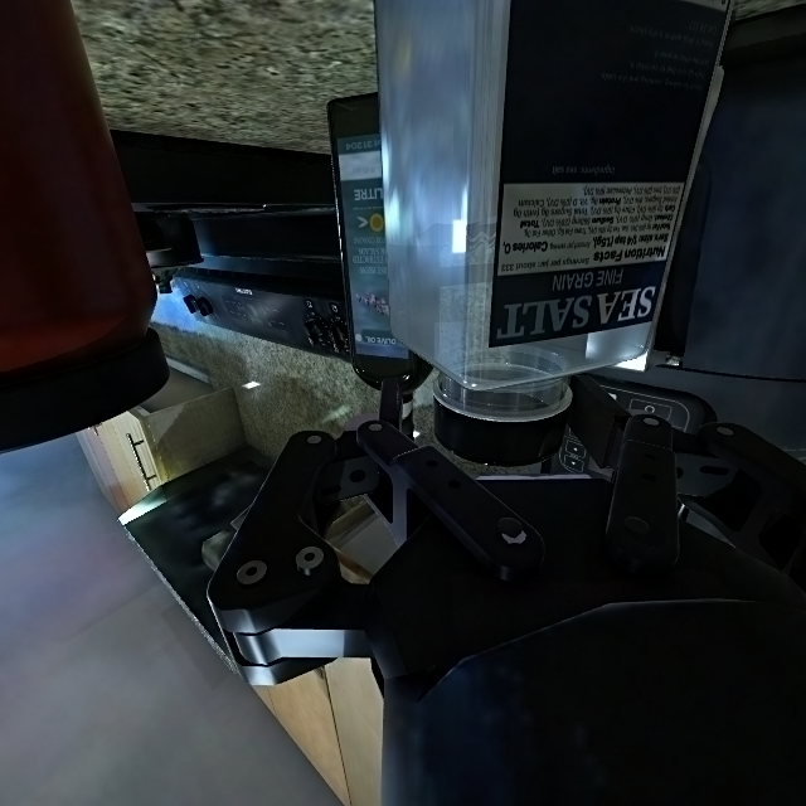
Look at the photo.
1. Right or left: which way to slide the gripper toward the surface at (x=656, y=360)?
right
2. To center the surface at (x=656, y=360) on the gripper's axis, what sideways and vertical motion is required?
right: 11.7 centimetres, down: 1.1 centimetres
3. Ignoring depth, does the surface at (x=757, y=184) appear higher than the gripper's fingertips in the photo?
yes
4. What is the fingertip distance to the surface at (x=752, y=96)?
18.5 centimetres
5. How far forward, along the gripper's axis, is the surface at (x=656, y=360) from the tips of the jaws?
6.1 centimetres
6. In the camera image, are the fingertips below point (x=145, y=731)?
no
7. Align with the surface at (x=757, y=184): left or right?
right
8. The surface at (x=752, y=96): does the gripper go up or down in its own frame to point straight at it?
up
